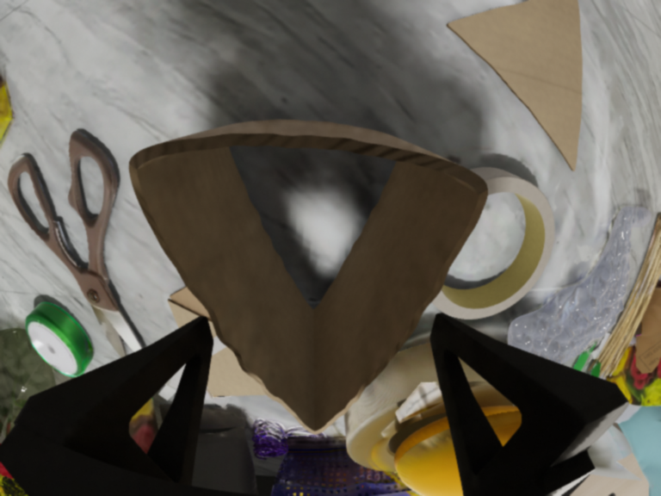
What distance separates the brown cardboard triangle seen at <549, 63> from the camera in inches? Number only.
5.0

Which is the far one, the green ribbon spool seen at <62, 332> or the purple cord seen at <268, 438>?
purple cord

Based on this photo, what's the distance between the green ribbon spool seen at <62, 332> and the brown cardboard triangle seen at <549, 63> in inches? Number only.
16.0

